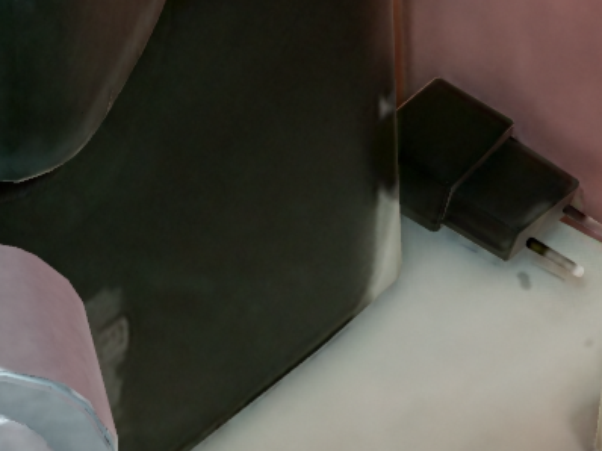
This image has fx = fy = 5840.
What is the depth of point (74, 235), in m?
1.445
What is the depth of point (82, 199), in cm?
144.2
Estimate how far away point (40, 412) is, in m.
1.146
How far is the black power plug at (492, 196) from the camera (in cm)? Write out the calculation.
True size ~ 3.1 cm
Opposite edges: (467, 240), (524, 143)
Size in pixels = sqrt((524 - 467)**2 + (240 - 143)**2) = 113 px
Depth = focal length * true size / size in pixels = 5840 * 3.1 / 113 = 160.2 cm
